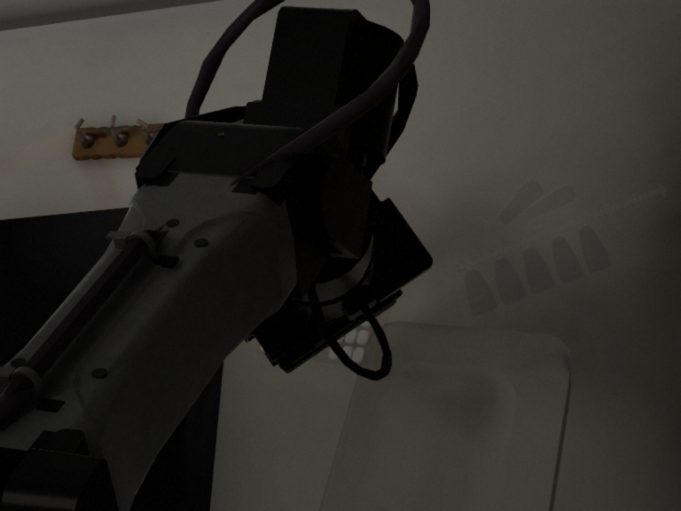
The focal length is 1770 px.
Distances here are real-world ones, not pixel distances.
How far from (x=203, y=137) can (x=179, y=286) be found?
0.109 m

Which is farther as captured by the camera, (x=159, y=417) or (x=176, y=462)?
(x=176, y=462)

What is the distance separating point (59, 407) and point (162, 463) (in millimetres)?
482

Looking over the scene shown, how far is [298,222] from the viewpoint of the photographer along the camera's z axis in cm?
72.0

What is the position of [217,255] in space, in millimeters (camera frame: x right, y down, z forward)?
(-47, 0, 671)

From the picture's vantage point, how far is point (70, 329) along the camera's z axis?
61.1cm

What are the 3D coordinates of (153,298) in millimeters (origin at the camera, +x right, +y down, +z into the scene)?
(-68, 16, 642)

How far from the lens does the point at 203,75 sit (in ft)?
2.894

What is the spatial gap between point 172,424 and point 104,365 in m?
0.049

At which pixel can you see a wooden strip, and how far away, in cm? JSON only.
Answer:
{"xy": [125, 139], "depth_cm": 117.6}

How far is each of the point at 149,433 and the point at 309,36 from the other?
0.795ft

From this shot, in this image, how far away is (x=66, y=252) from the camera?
1156 millimetres

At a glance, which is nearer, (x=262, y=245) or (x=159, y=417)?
(x=159, y=417)

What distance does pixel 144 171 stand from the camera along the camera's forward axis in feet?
2.357

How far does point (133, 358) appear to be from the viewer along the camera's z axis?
2.021ft

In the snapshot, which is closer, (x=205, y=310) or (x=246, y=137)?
(x=205, y=310)

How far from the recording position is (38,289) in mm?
1148

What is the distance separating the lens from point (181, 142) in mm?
739
